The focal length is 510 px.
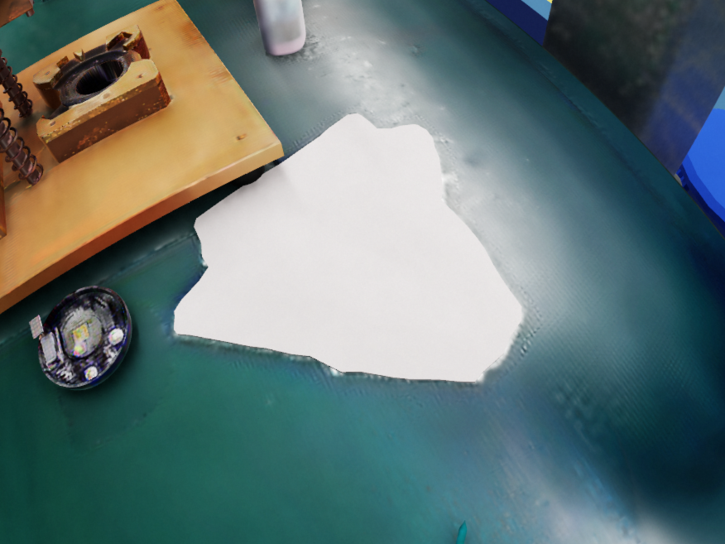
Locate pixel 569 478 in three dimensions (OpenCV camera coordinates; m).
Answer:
(0.067, 0.066, 0.145)

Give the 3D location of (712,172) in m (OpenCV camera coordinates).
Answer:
(0.501, -0.155, 0.605)

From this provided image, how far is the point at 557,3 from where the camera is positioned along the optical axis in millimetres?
279

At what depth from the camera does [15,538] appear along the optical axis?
0.140 meters

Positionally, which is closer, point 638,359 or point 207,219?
point 638,359

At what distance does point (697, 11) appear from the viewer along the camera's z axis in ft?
0.645

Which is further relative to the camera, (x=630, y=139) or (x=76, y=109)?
(x=630, y=139)

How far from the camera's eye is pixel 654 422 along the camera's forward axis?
0.152 metres

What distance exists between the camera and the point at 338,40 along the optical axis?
0.273m

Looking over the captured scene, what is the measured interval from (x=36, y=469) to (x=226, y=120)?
0.160 meters

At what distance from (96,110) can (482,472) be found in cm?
21.1

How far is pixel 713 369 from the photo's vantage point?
0.160 metres

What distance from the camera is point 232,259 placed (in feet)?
0.633

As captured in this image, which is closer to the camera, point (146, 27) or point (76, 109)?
point (76, 109)

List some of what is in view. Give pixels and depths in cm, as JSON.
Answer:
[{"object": "orange toggle press", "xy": [4, 165], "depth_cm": 21.1}, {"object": "white cloth", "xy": [336, 286], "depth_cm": 18.3}, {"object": "white glue bottle", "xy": [277, 12], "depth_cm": 24.1}]

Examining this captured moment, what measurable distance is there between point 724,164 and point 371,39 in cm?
63.2

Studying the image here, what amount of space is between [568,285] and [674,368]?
52mm

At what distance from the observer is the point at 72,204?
19.0 centimetres
